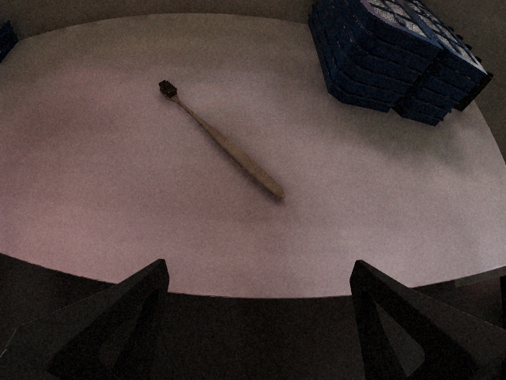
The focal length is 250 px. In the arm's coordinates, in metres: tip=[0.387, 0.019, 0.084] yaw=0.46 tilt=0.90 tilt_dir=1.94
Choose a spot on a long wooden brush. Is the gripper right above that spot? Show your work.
Long wooden brush: pixel (164, 85)
Spot straight below the gripper: (246, 283)
Offset right in the picture ≈ -0.091 m
Offset up in the picture ≈ 0.180 m
Picture right, in the arm's axes = (cos(yaw), sin(yaw)) = (cos(0.46), sin(0.46)) = (0.896, 0.444)
Picture up, in the arm's axes = (-sin(yaw), cos(yaw)) = (-0.444, 0.896)
Move = offset right × picture right + offset up × picture up = -0.091 × (0.896, 0.444) + 0.180 × (-0.444, 0.896) = (-0.161, 0.121) m
New position = tip + move = (0.387, 0.019) + (-0.161, 0.121) = (0.226, 0.140) m
Length of the move = √((-0.161)² + 0.121²) = 0.201 m
Lined up (within 0.02 m)? 0.201 ≥ 0.02, so no
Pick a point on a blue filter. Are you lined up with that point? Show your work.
Blue filter: pixel (402, 22)
Spot straight below the gripper: (246, 283)
Offset right in the picture ≈ 0.134 m
Offset up in the picture ≈ 0.212 m
Picture right, in the arm's axes = (cos(yaw), sin(yaw)) = (cos(0.46), sin(0.46)) = (0.896, 0.444)
Picture up, in the arm's axes = (-sin(yaw), cos(yaw)) = (-0.444, 0.896)
Move = offset right × picture right + offset up × picture up = 0.134 × (0.896, 0.444) + 0.212 × (-0.444, 0.896) = (0.026, 0.249) m
New position = tip + move = (0.387, 0.019) + (0.026, 0.249) = (0.413, 0.268) m
Length of the move = √(0.026² + 0.249²) = 0.250 m
Lined up (within 0.02 m)? 0.250 ≥ 0.02, so no
